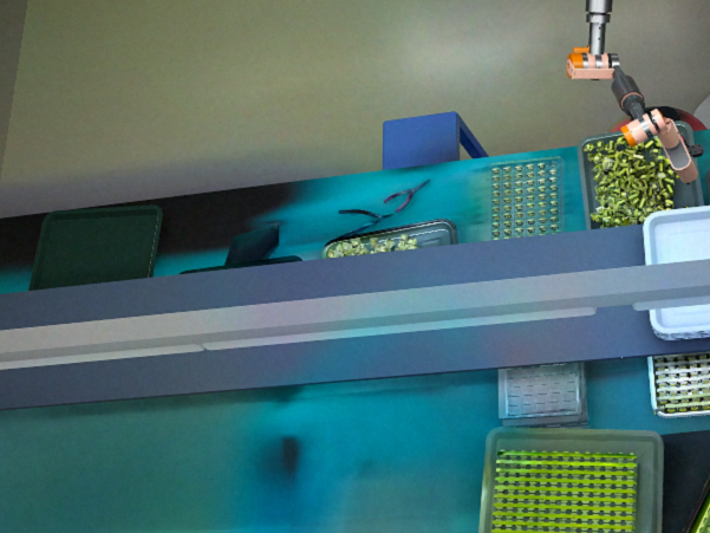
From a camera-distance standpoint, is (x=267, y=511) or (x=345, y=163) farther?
(x=345, y=163)

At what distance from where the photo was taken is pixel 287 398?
3.49 m

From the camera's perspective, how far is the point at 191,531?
11.181 feet

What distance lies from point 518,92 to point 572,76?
1187 millimetres

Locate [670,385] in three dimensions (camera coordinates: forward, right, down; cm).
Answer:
(319.5, 75.5, 28.6)

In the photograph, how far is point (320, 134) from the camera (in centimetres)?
469.0

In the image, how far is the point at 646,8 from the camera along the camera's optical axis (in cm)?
452.0

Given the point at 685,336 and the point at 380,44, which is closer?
the point at 685,336

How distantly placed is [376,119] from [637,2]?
0.97m

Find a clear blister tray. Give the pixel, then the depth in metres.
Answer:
[502,212], 3.517 metres

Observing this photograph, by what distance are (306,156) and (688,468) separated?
2012mm

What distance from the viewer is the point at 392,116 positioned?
4634 mm

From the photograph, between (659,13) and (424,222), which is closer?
(424,222)

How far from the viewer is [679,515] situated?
3072mm

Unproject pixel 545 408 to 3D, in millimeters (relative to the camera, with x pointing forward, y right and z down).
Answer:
(3206, 457, 340)

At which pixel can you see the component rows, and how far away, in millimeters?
(676, 405), 3158 millimeters

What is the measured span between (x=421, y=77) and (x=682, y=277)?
2935 mm

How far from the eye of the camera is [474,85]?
4590 mm

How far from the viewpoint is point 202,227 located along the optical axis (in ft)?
12.43
